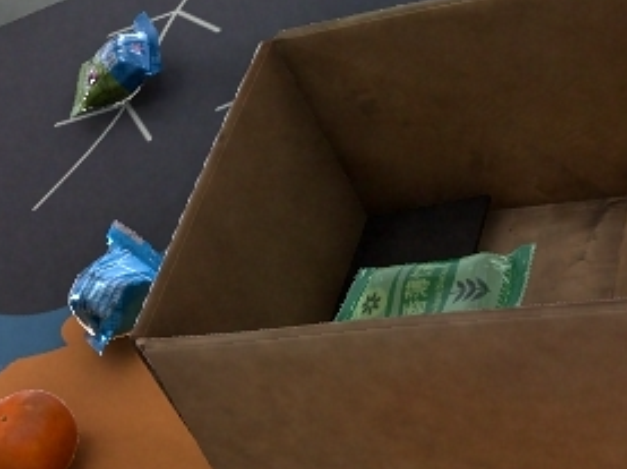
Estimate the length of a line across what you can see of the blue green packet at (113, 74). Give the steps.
Real size ~ 5.6 cm
Edges: (72, 111), (158, 36)
Apparent size = sqrt((158 - 72)**2 + (111 - 36)**2) = 114 px
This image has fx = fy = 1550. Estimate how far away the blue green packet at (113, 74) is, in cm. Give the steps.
Distance = focal length * real size / apparent size = 1550 * 5.6 / 114 = 76.1 cm
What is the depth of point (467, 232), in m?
0.58
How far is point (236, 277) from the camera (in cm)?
52.4
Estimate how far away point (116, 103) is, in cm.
76.3
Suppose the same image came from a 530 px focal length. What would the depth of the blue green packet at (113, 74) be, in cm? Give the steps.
Distance = focal length * real size / apparent size = 530 * 5.6 / 114 = 26.0 cm
